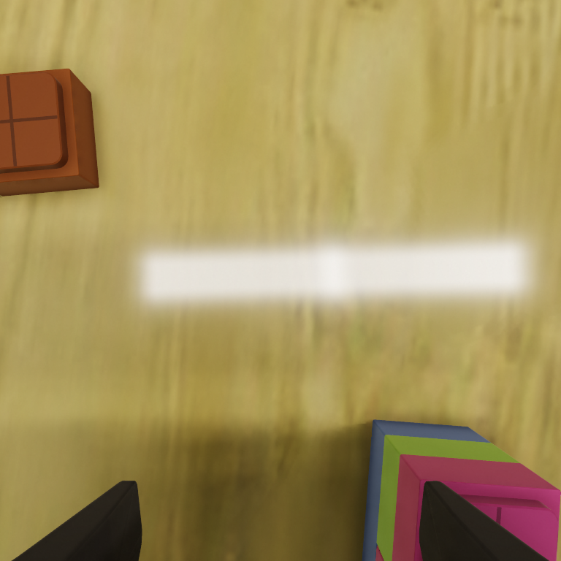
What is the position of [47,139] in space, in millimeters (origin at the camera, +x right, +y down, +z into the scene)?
(-66, -40, 156)

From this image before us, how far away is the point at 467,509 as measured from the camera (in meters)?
0.087

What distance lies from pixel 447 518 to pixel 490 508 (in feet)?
0.118

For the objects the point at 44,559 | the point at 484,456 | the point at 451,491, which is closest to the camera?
the point at 44,559

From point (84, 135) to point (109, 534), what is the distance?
0.405 feet

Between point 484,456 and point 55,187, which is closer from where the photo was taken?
point 484,456

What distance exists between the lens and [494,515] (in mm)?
118

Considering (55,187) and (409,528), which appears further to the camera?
(55,187)

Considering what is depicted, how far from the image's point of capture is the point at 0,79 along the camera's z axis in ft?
0.512

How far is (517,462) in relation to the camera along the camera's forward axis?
0.142 m

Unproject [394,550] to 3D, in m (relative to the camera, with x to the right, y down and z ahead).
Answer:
(0.029, 0.068, 0.139)

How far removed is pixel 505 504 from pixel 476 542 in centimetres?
4.8

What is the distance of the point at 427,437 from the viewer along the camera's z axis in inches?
6.37

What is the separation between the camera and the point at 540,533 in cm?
11.8

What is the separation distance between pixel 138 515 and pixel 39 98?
0.384 feet

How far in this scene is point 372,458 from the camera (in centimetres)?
17.5

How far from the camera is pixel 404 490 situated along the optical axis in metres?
0.135
